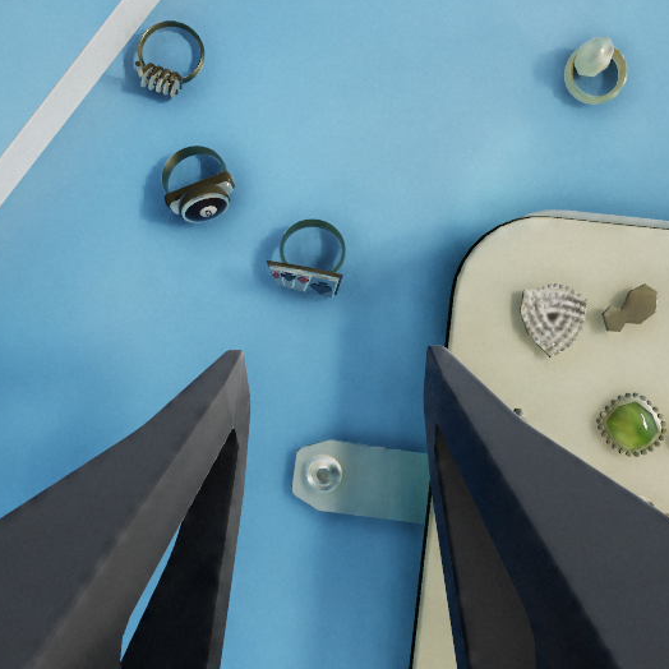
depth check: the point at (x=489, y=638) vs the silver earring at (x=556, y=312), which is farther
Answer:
the silver earring at (x=556, y=312)
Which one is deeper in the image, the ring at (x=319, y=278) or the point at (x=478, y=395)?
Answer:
the ring at (x=319, y=278)
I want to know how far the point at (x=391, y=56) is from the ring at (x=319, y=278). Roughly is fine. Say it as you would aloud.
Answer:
seven centimetres
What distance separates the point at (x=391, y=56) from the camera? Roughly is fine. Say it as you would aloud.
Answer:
eighteen centimetres
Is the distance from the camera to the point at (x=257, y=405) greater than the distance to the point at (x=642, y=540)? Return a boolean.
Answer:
true
